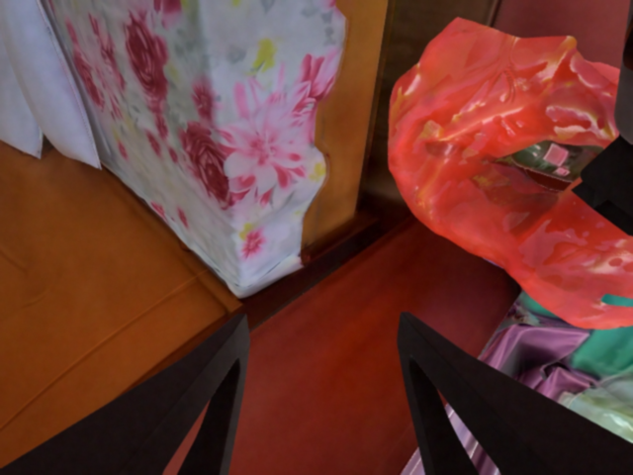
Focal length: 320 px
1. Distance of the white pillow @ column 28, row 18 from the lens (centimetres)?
74.8
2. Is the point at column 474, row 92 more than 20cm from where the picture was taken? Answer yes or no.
yes
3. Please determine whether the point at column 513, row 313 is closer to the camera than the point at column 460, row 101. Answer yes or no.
no
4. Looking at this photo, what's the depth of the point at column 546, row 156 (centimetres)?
51.6
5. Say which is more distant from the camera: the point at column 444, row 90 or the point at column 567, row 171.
point at column 567, row 171
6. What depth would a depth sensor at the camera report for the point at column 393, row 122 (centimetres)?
43.8
